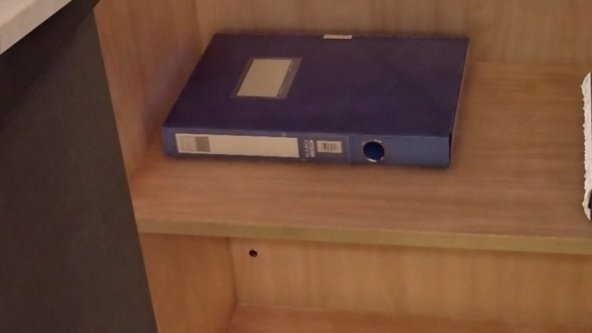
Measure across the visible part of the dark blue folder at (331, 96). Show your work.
Real size ≈ 32.0 cm
Endpoints: (181, 91), (460, 102)
Size in the image = √((460 - 181)² + (102 - 91)²) = 279 px
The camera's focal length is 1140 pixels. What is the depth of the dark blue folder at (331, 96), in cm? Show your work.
Distance = focal length × real size / size in the image = 1140 × 32.0 / 279 = 130.8 cm
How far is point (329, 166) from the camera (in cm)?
123.0
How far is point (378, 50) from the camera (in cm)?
135.8
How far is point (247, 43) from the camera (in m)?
1.402
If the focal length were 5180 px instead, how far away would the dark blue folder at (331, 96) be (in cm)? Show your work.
Distance = focal length × real size / size in the image = 5180 × 32.0 / 279 = 594.1 cm
